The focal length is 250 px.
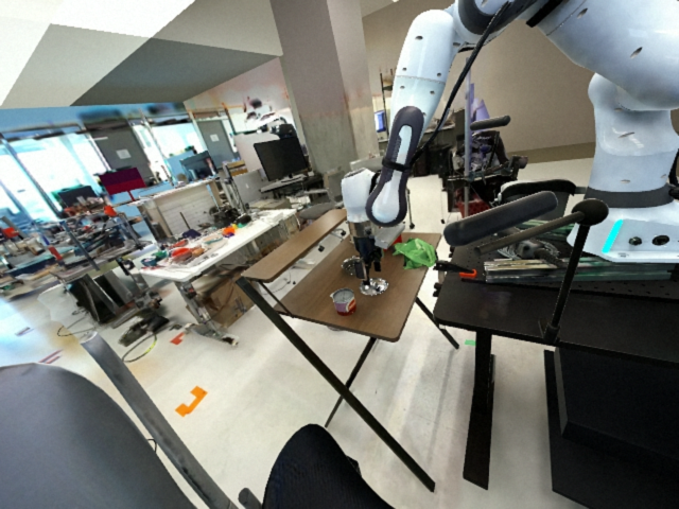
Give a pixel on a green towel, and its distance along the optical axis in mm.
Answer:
[415, 259], 881 mm

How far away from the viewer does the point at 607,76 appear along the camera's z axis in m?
0.44

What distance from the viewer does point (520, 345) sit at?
1329 mm

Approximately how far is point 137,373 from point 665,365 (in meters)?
2.42

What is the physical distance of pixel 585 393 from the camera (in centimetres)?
82.9

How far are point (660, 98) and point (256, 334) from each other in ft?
6.58

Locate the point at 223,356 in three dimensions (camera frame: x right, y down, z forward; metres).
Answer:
(-0.790, 0.696, 1.703)

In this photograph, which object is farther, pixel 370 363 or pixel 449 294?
pixel 370 363

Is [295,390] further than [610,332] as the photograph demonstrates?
Yes

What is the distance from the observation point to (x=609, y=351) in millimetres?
429

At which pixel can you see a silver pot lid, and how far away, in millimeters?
(371, 290), 831 millimeters

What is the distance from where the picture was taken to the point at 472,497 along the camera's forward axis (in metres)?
0.86

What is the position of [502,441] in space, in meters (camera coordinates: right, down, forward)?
(0.637, 0.733, 0.980)

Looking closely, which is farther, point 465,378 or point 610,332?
point 465,378

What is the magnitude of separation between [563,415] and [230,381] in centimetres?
156.9

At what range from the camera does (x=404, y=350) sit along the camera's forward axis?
57.02 inches

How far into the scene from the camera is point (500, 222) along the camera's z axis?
0.29 metres

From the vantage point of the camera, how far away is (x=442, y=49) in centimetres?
47.6

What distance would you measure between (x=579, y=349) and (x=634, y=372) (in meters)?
0.74
